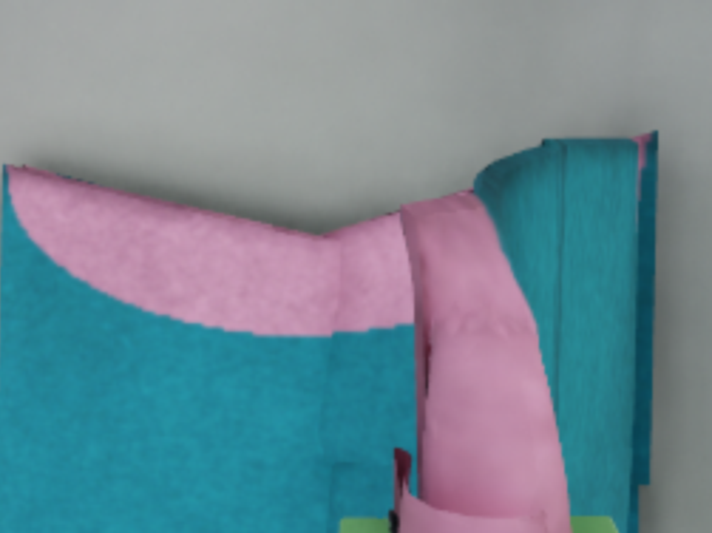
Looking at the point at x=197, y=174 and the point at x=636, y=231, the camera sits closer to the point at x=636, y=231.
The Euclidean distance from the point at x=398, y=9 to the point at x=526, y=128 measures 4.4 centimeters.
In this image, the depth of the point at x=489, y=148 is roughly 32.6 centimeters.
